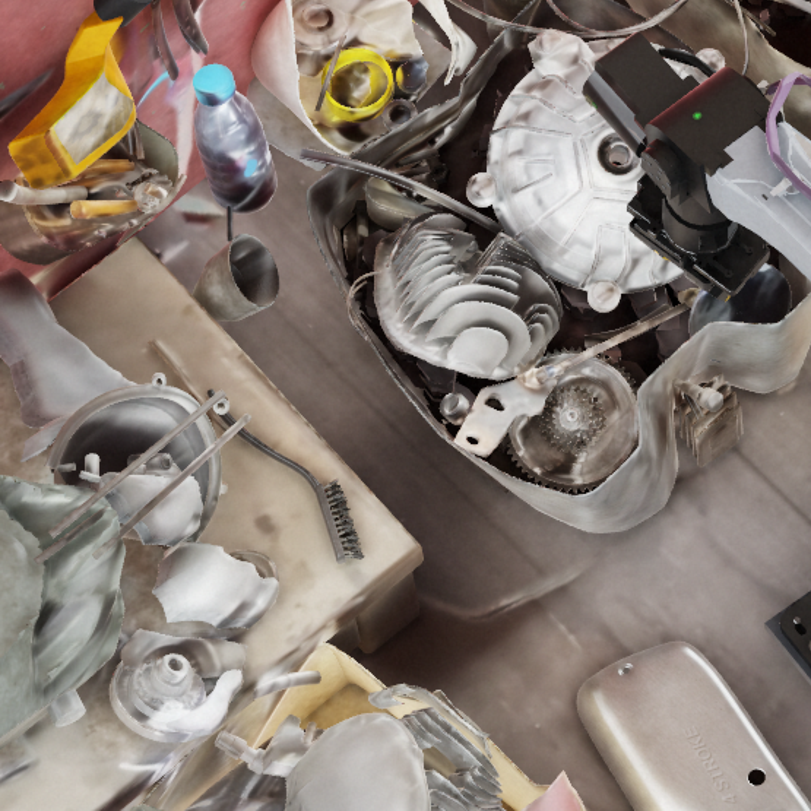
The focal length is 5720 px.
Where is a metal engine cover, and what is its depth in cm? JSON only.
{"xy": [696, 754], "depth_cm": 401.5}
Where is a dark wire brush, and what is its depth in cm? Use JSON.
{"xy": [339, 554], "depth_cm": 398.2}
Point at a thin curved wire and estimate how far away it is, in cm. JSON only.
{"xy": [554, 8], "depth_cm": 414.5}
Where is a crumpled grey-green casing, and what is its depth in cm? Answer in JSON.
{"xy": [73, 591], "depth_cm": 388.5}
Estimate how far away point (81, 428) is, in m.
3.931
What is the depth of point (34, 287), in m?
4.060
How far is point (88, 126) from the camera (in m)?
3.946
